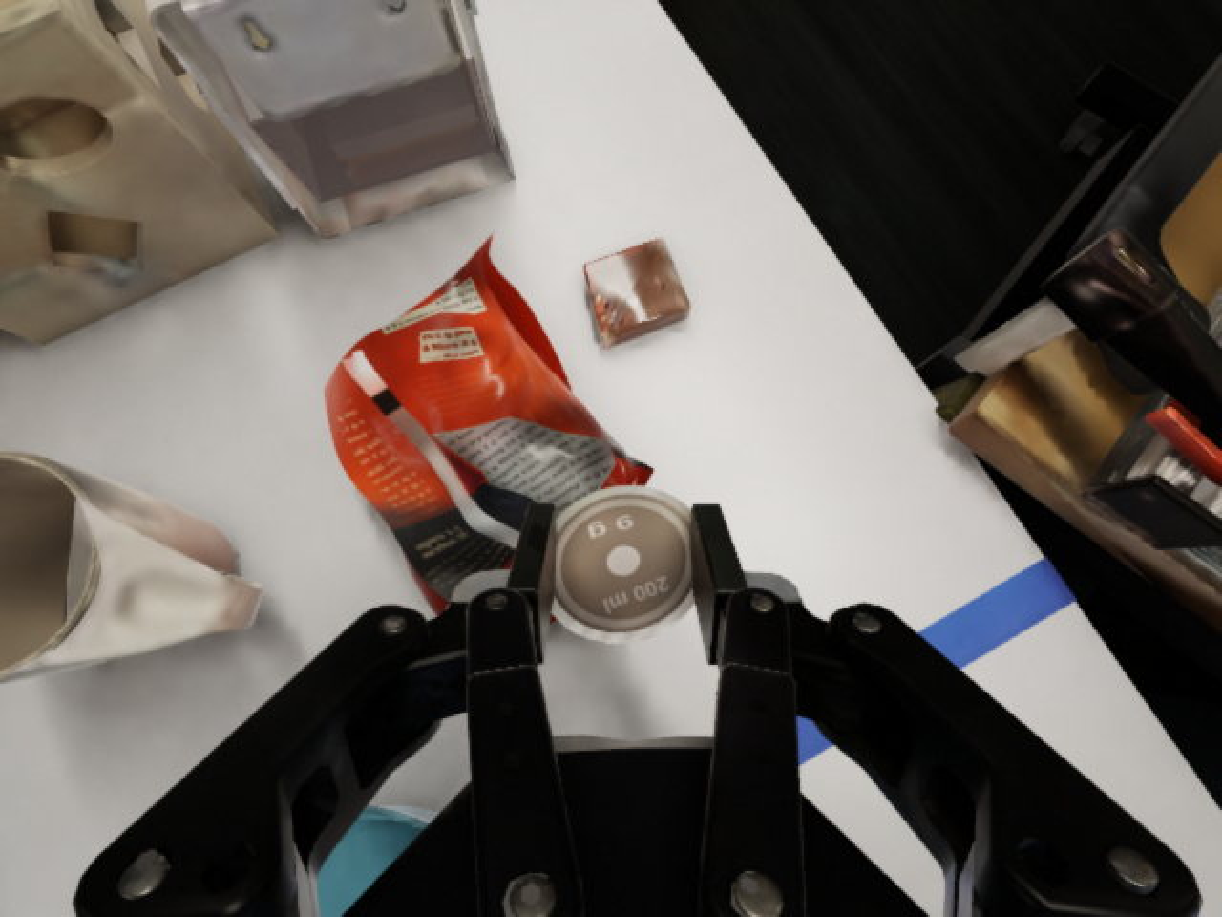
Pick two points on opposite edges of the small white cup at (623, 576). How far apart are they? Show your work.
True size ≈ 4.2 cm
Endpoints: (623, 485), (623, 643)
Apparent size = 643 - 485 = 158 px
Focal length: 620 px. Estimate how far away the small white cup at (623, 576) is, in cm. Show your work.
Distance from the camera = focal length × true size / apparent size = 620 × 4.2 / 158 = 16.5 cm
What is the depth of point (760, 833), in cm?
7.6
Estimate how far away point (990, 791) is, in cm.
8.6
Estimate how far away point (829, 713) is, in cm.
12.0
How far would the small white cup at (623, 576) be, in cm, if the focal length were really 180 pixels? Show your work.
Distance from the camera = focal length × true size / apparent size = 180 × 4.2 / 158 = 4.8 cm
